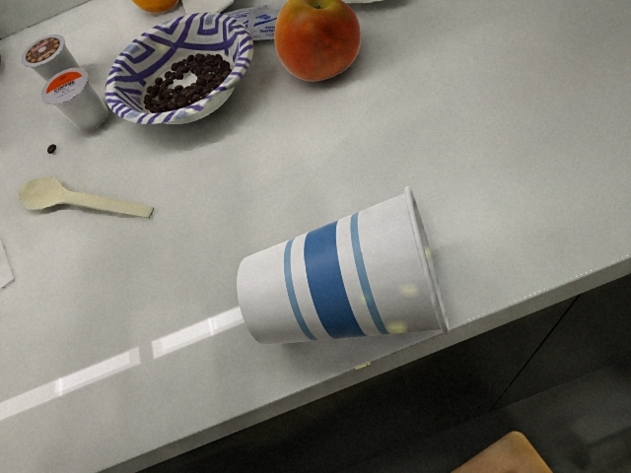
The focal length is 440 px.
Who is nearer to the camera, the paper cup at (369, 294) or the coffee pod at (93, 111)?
the paper cup
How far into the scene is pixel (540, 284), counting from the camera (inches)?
11.3 inches
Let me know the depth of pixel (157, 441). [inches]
11.5 inches
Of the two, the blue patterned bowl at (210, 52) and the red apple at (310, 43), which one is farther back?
the blue patterned bowl
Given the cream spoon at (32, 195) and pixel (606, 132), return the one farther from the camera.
the cream spoon at (32, 195)
